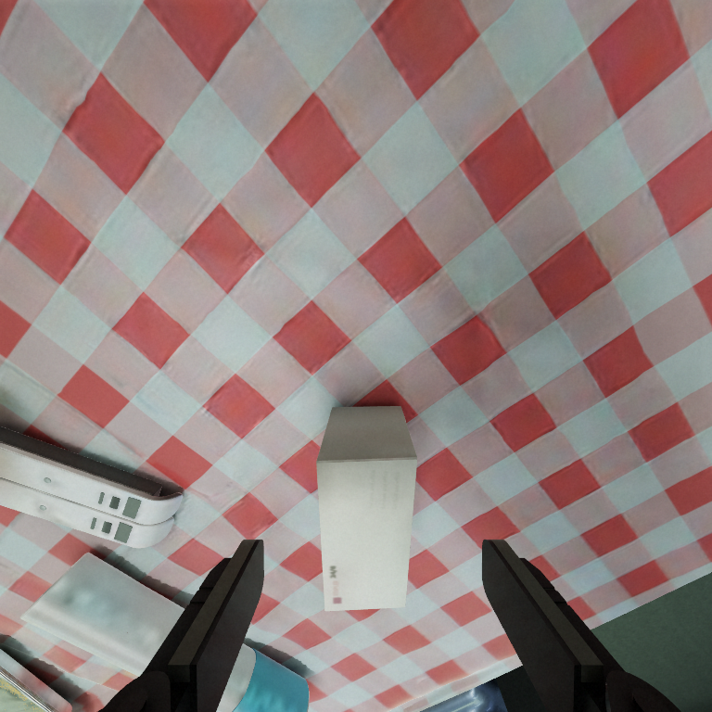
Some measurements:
The 3D distance between the white elongated block at (64, 479) and the white blue roll at (131, 613) comes to 14.1 centimetres.
Seen from the camera, the surface at (373, 554) lies at a depth of 14.1 centimetres.
The real-world distance between the white box at (349, 476) and the surface at (373, 554) is approximately 6.2 centimetres.
The Euclidean distance from the surface at (135, 50) to the surface at (19, 337) measures 19.8 centimetres.
From the viewpoint of this photo, the white elongated block at (64, 479) is 17.6 centimetres away.
The depth of the white box at (349, 476) is 12.4 centimetres.
From the viewpoint of this photo, the white blue roll at (131, 613) is 20.5 centimetres away.
In this image, the depth of the surface at (196, 70) is roughly 12.1 centimetres.
